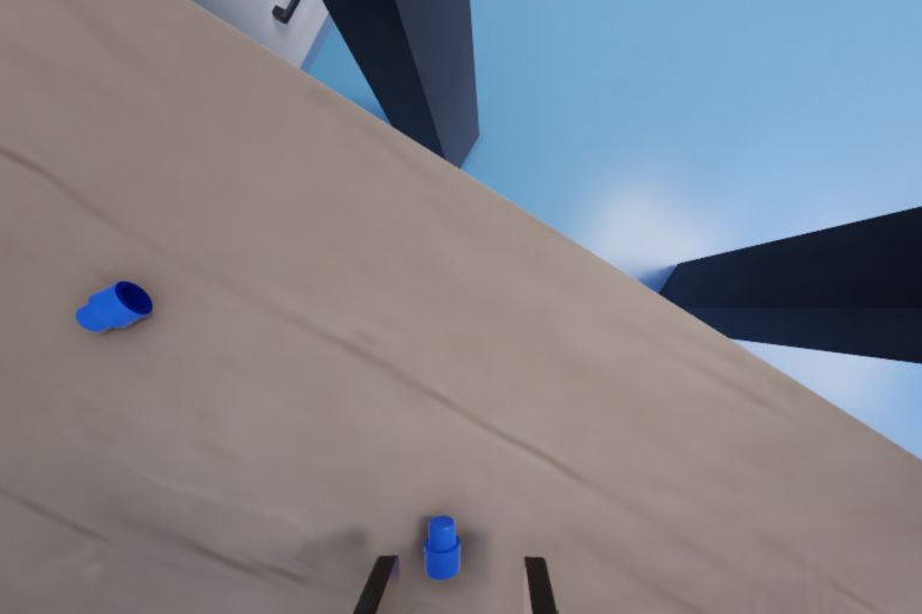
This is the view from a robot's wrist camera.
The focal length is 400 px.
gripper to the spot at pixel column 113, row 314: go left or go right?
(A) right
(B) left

B

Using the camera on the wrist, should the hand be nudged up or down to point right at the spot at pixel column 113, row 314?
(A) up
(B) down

A

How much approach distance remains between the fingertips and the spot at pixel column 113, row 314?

1.5 centimetres.

